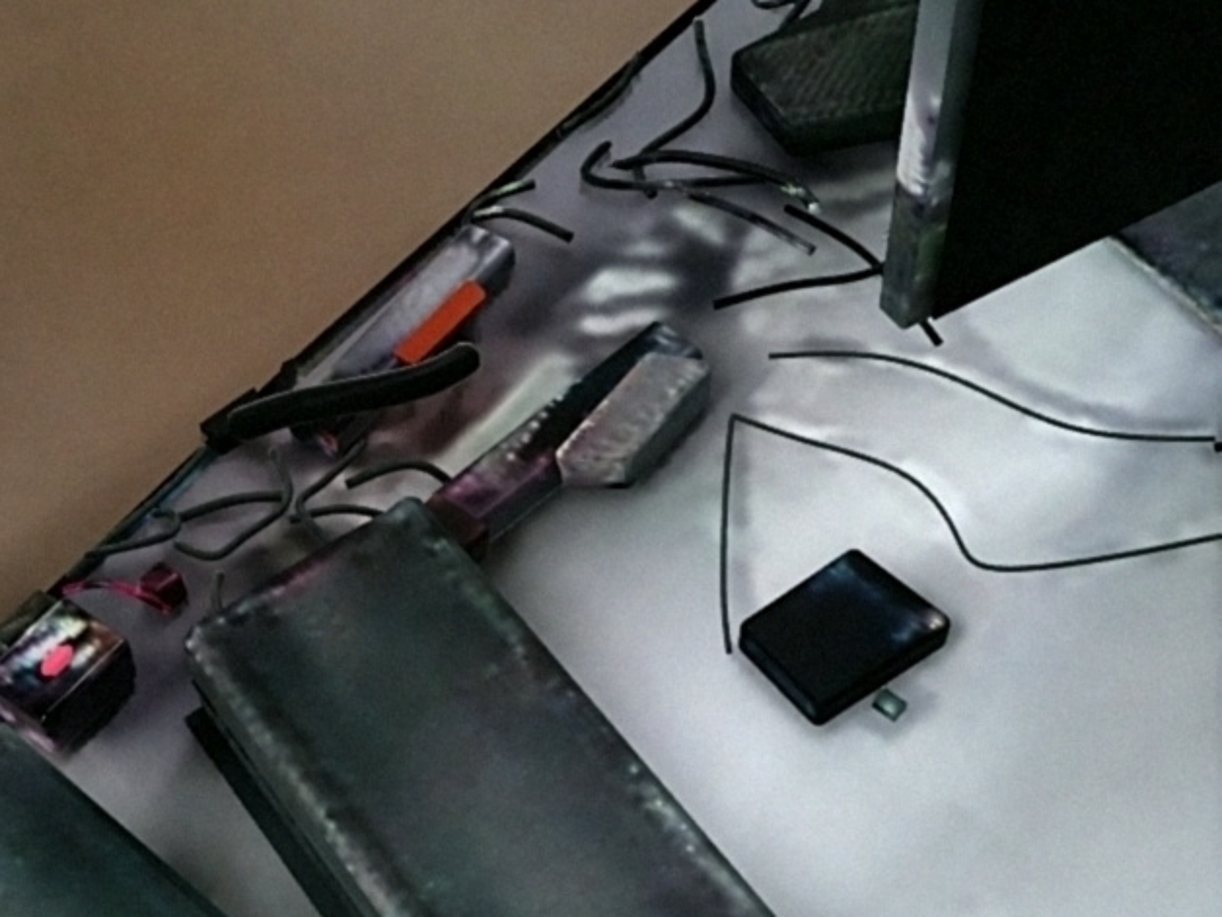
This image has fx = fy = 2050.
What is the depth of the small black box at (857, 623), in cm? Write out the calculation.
Actual size ~ 7.2 cm
Endpoints: (770, 681), (911, 588)
Size in the image = sqrt((911 - 770)**2 + (681 - 588)**2) = 169 px
Depth = focal length * actual size / size in the image = 2050 * 7.2 / 169 = 87.3 cm
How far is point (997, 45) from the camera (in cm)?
70.4
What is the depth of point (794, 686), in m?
0.834
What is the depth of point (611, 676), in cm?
86.0
